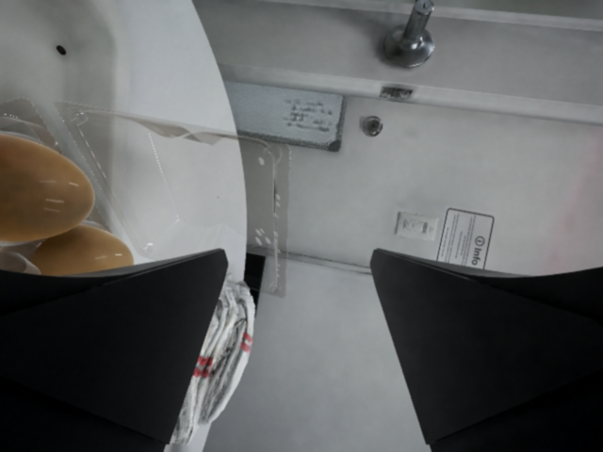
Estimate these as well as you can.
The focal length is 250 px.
Q: Along the approach direction, how far is the point at (203, 84) past the fingertips (millimeters)?
A: 261 mm.
Q: The point at (228, 288) is on the left or the right of the end effector?
A: Left.
Q: Where does the towel at (241, 346) sit laterally compared with the fingertips (millimeters)?
A: Left 89 mm.
Q: The distance from the gripper fingertips to the point at (57, 79) is what (millimeters)?
A: 178 mm.
Q: What's the sideways correction so the jaws line up with the point at (203, 84) (millimeters)?
A: Left 119 mm.
Q: What is the forward (approach-axis) distance from the jaw tips to the towel at (241, 346) (millimeters)?
A: 75 mm.
